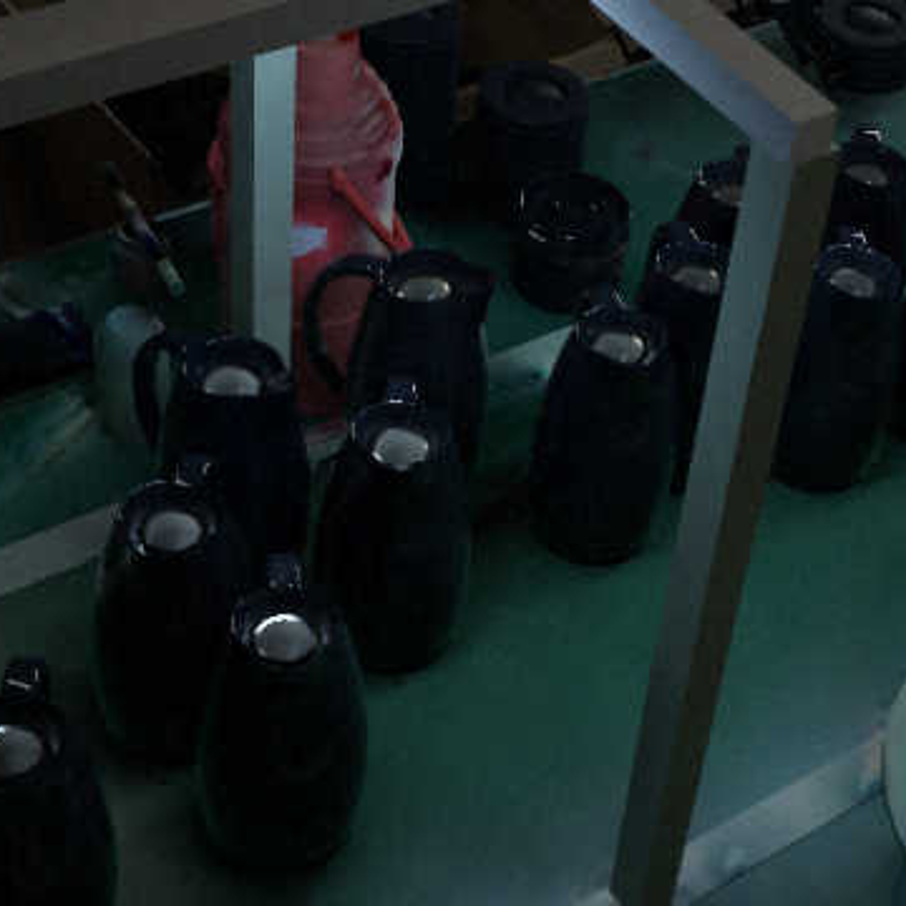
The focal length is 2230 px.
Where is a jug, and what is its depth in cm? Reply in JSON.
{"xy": [391, 572], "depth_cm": 174.1}
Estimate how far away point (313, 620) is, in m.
1.591
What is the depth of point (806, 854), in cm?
177.3
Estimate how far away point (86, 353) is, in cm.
203.1
